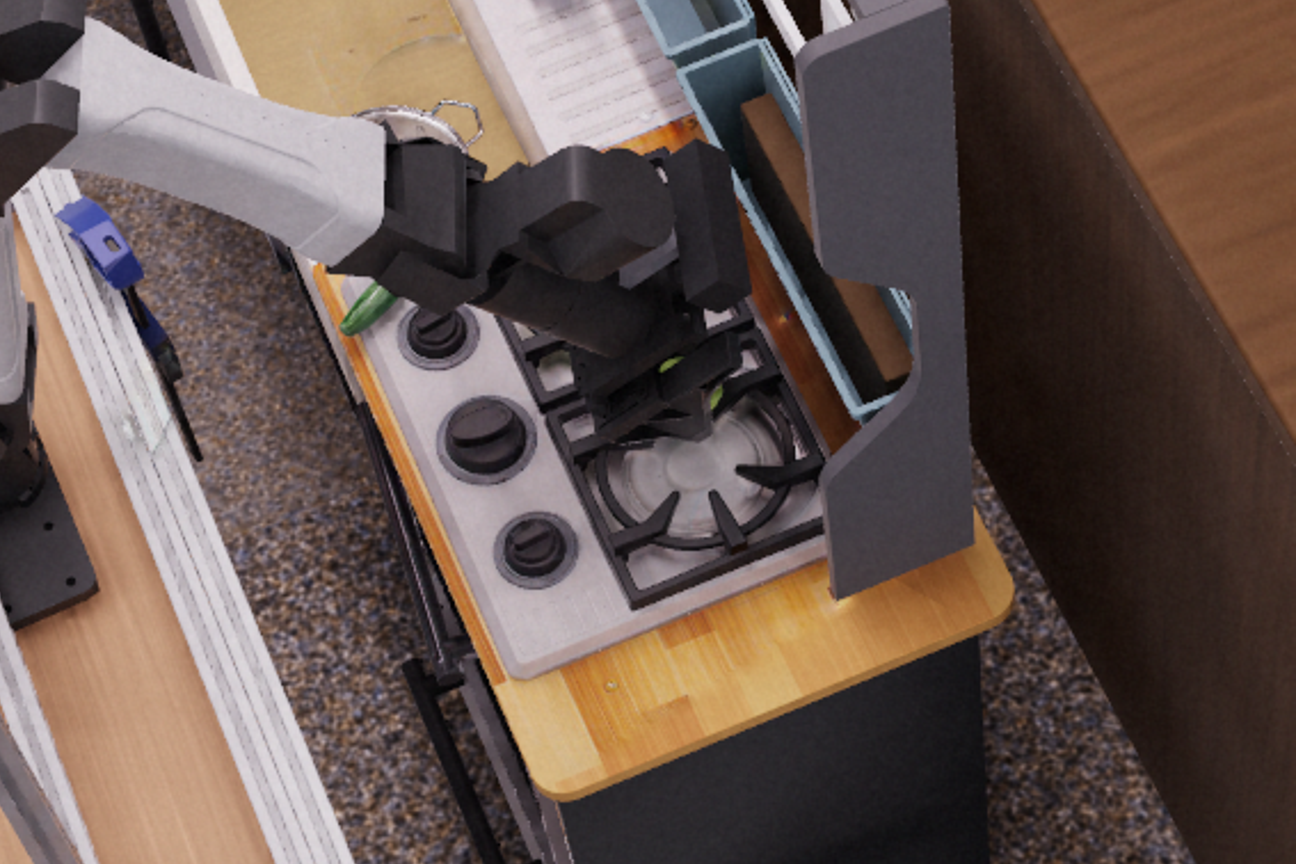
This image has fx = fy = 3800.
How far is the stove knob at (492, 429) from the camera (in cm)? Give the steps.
True span ≈ 4.6 cm
Edges: (457, 464), (513, 409)
Apparent span = √((513 - 457)² + (464 - 409)²) = 78 px
Distance = focal length · true span / apparent span = 3800 · 4.6 / 78 = 224.1 cm
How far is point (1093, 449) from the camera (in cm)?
239.4
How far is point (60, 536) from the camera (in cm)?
221.4
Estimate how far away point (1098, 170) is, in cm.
211.8
